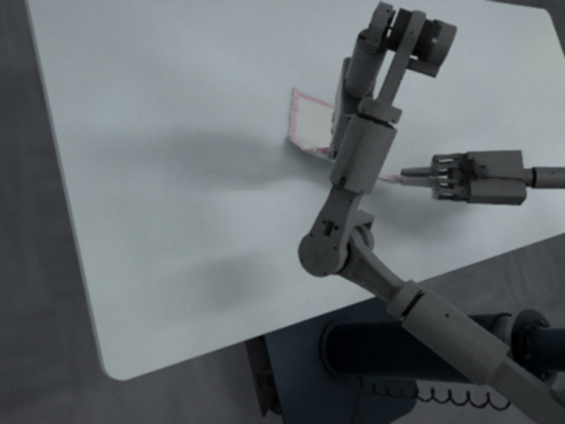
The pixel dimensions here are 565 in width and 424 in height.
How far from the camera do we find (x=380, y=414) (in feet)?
5.10

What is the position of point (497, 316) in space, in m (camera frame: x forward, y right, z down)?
(1.082, 0.465, 0.226)

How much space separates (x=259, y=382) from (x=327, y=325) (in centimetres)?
26.6

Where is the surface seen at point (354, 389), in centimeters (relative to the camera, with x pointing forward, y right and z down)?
(152.4, 22.2, 54.7)

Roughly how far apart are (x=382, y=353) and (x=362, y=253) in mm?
725

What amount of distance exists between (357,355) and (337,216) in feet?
2.81

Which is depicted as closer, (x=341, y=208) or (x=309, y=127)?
(x=341, y=208)

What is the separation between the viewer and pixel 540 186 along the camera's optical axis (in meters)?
0.91

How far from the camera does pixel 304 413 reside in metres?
1.41

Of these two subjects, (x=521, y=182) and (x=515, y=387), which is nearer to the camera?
(x=515, y=387)

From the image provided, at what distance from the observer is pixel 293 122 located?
0.98 meters

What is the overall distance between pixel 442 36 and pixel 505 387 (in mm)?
403

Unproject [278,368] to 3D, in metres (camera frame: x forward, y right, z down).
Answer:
(1.399, -0.012, 0.445)

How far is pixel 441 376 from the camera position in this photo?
1165 mm

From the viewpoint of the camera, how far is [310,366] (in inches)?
57.39

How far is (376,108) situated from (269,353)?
0.98 metres

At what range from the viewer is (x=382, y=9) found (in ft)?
1.81

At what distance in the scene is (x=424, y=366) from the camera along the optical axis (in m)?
1.18

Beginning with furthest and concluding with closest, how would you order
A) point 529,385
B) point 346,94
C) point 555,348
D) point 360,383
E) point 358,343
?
point 360,383
point 358,343
point 555,348
point 346,94
point 529,385

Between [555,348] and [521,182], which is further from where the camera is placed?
[555,348]

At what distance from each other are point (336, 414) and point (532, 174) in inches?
36.17

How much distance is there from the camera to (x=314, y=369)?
1.46 m

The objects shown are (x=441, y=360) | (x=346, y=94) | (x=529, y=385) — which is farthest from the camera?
(x=441, y=360)
